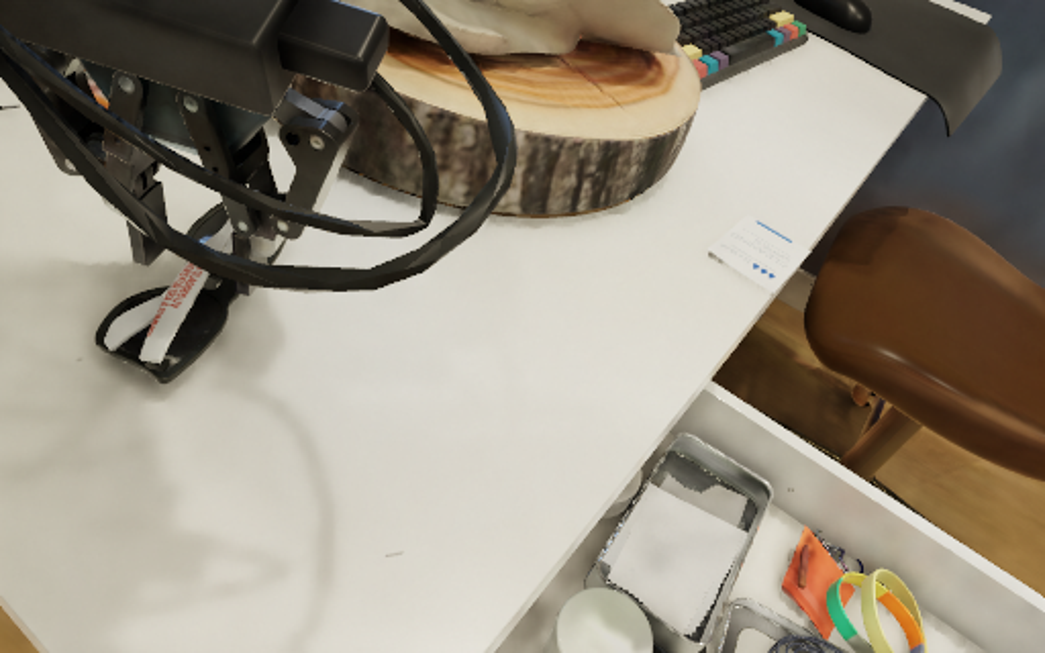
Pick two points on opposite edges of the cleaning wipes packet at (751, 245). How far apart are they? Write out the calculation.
Real size ≈ 5.4 cm
Opposite edges: (729, 231), (791, 273)
Size in pixels = √((791 - 729)² + (273 - 231)²) = 75 px
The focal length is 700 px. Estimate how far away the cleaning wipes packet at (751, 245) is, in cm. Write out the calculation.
Distance = focal length · real size / size in pixels = 700 · 5.4 / 75 = 50.4 cm
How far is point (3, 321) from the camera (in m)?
0.32
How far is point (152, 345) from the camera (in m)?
0.30
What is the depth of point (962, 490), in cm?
145.7
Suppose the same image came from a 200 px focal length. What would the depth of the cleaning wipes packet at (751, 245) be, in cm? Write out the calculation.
Distance = focal length · real size / size in pixels = 200 · 5.4 / 75 = 14.4 cm
